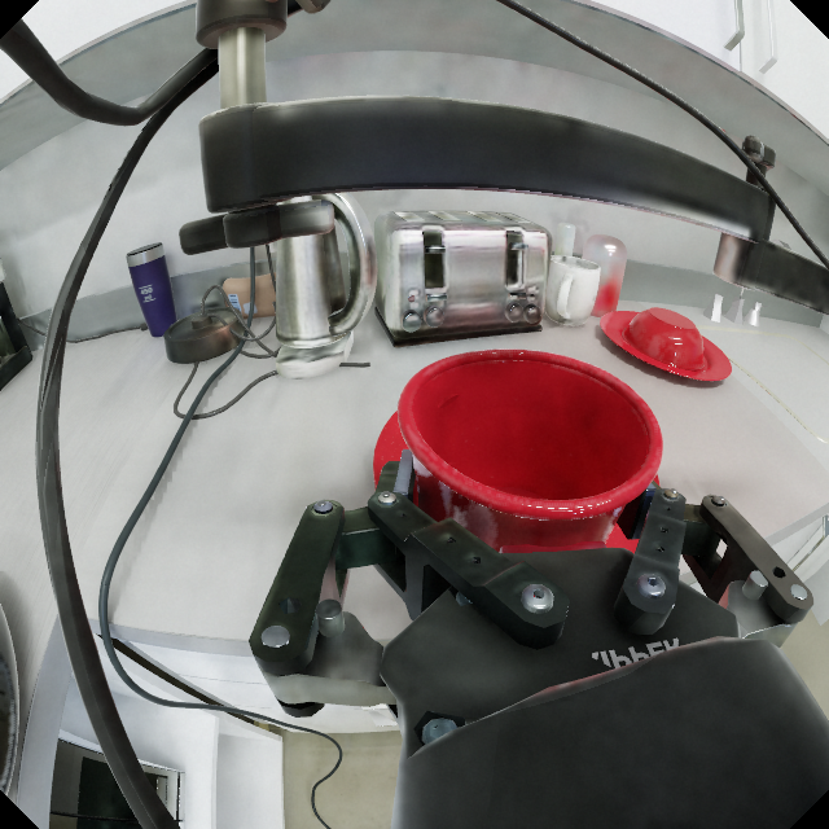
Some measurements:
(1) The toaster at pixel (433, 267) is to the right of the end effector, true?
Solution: no
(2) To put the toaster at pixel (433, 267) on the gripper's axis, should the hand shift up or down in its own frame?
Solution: up
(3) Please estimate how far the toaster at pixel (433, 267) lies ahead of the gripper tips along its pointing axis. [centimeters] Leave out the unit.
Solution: 39.0
